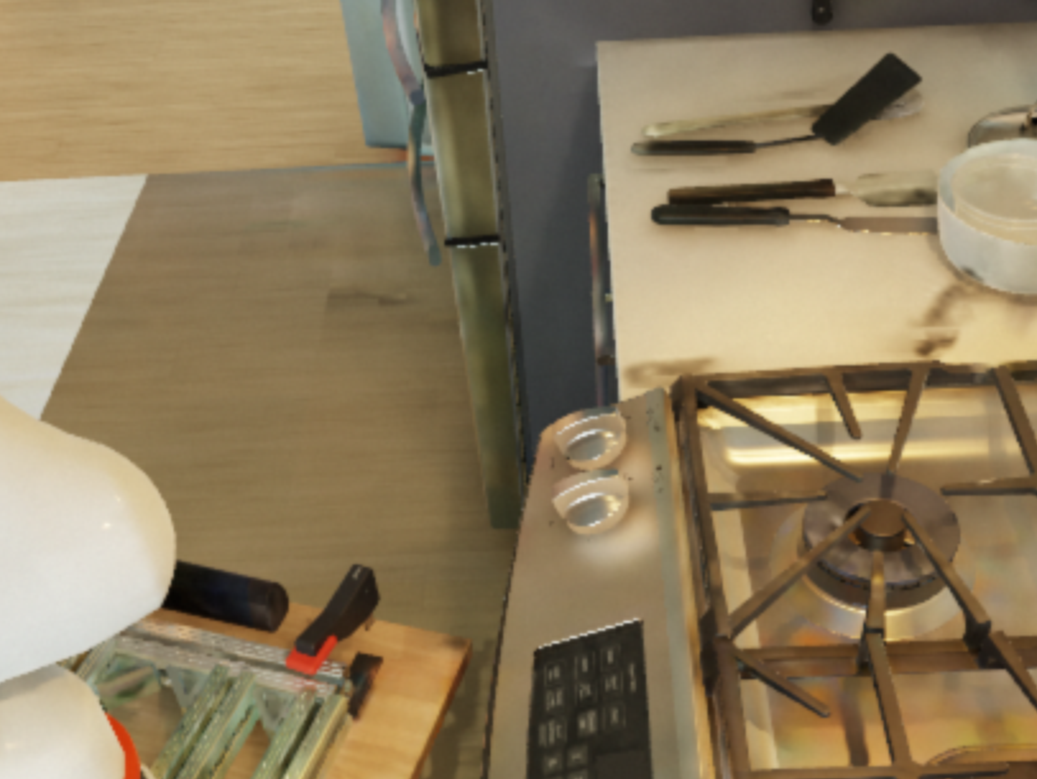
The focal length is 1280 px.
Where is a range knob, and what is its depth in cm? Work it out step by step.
Location: (598, 438)
Edge pixels: (562, 452), (624, 421)
Span in pixels = √((624 - 562)² + (452 - 421)²) = 69 px
Actual span ≈ 5.5 cm
Depth = focal length × actual span / span in pixels = 1280 × 5.5 / 69 = 102.0 cm
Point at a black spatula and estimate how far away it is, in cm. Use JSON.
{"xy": [897, 75], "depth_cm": 133.1}
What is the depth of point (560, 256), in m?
1.745
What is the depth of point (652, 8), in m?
1.497
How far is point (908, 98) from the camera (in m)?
1.378
